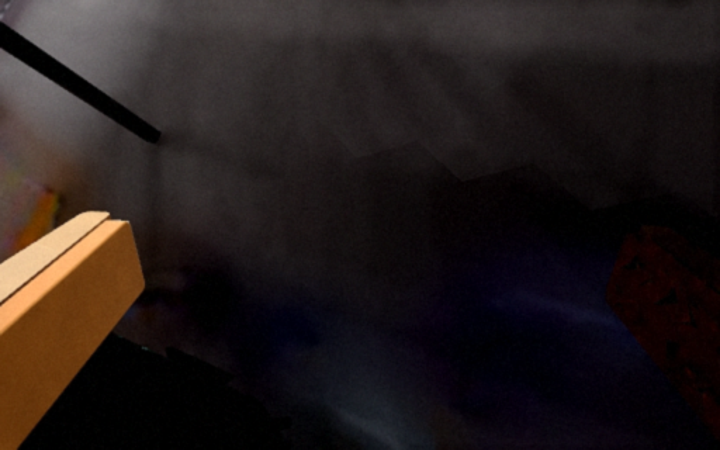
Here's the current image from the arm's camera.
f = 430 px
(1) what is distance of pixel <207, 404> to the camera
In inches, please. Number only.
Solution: 27.3
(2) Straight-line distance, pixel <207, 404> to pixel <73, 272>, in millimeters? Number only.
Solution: 732
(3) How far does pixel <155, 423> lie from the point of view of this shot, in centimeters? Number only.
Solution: 71.0
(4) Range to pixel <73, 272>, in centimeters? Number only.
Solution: 5.1
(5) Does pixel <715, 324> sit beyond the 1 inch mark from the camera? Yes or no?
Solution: Yes.
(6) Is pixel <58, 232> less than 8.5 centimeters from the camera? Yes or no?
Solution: Yes.
